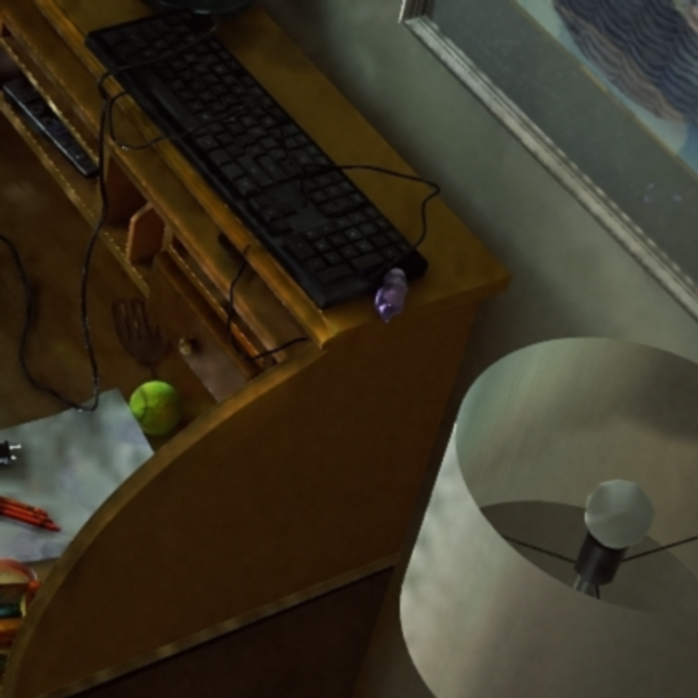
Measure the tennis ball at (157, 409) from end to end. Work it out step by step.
Real size ≈ 6.1 cm
Edges: (144, 384), (169, 430)
Size in pixels = √((169 - 144)² + (430 - 384)²) = 52 px
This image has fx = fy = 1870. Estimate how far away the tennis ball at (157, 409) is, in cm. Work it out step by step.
Depth = focal length · real size / size in pixels = 1870 · 6.1 / 52 = 219.4 cm
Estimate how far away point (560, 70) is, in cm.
178.8
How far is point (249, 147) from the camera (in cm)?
191.4
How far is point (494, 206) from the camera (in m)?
1.97
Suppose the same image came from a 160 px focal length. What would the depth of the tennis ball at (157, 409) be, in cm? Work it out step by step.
Depth = focal length · real size / size in pixels = 160 · 6.1 / 52 = 18.8 cm
